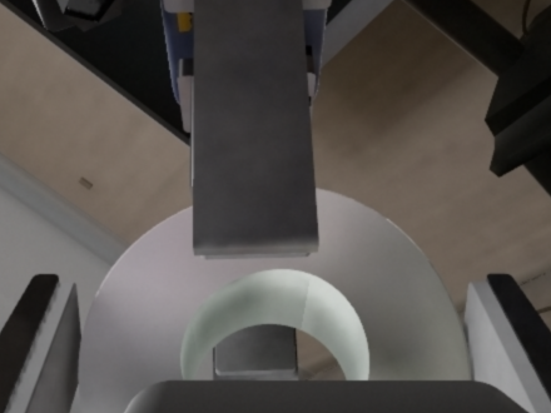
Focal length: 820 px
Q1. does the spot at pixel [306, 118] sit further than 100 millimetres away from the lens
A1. yep

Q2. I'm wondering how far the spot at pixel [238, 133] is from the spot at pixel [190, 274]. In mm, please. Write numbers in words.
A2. thirty millimetres

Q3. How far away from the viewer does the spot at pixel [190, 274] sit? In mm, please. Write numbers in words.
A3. one hundred forty-five millimetres

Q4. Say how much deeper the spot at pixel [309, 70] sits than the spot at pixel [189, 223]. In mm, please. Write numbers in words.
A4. seventy-one millimetres

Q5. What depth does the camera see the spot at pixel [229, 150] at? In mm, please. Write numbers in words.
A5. one hundred twenty-eight millimetres

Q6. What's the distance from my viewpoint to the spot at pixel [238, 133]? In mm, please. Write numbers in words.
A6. one hundred twenty-nine millimetres

